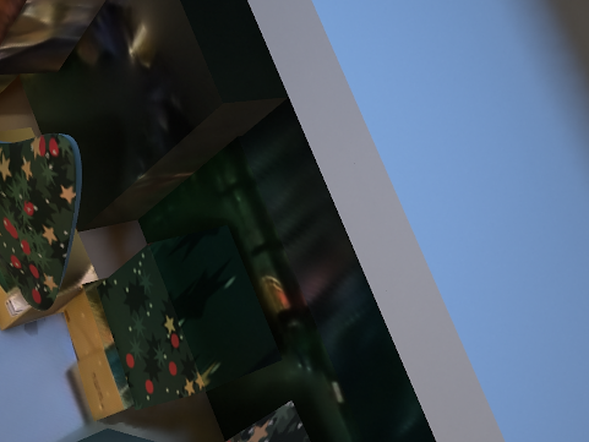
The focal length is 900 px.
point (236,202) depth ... 694 mm
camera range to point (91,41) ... 684 mm
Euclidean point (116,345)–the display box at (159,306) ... 63 mm
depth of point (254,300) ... 671 mm
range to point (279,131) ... 715 mm
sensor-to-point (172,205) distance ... 746 mm
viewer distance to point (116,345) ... 669 mm
